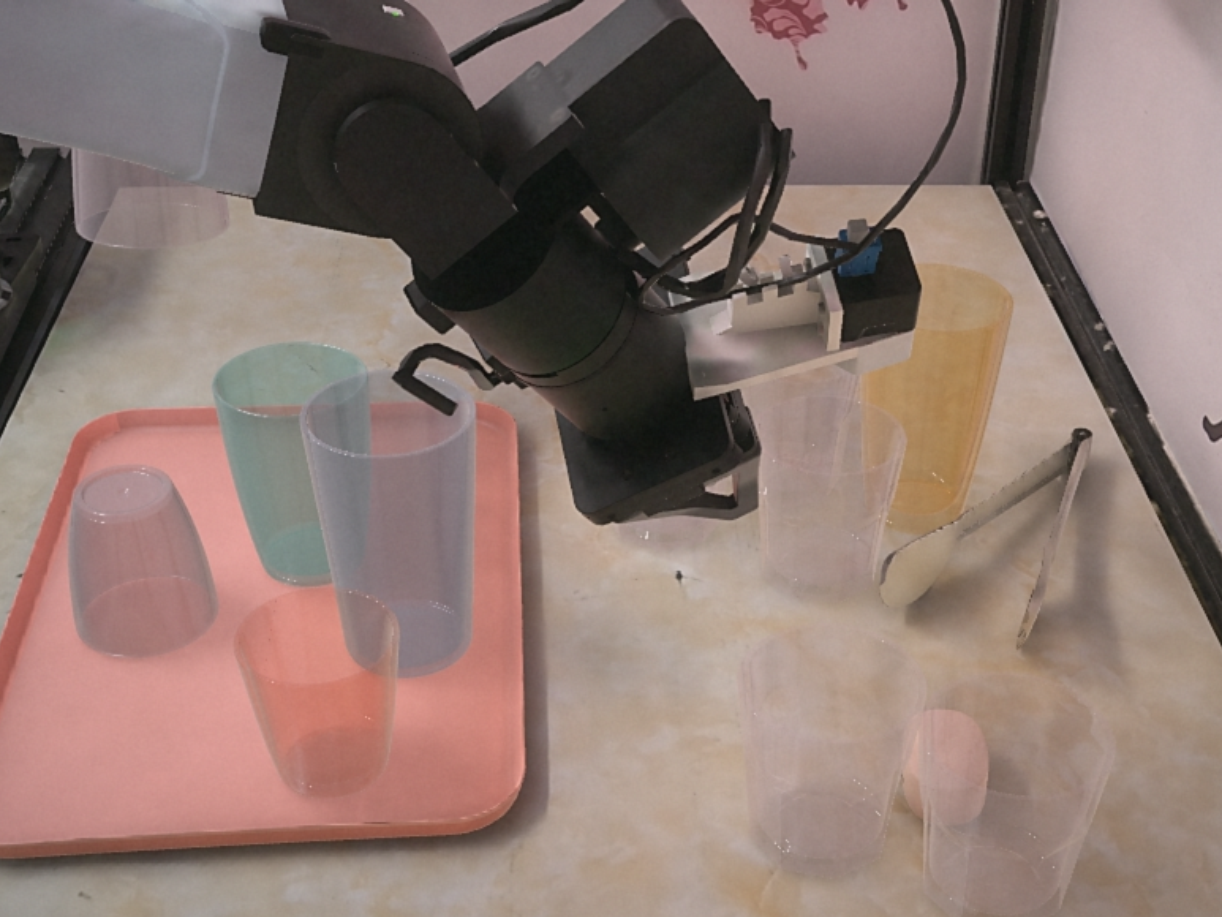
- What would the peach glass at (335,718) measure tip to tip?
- That's around 98 millimetres.
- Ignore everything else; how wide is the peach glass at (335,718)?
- Looks like 66 millimetres.
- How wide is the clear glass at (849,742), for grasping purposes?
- Best guess: 73 millimetres.
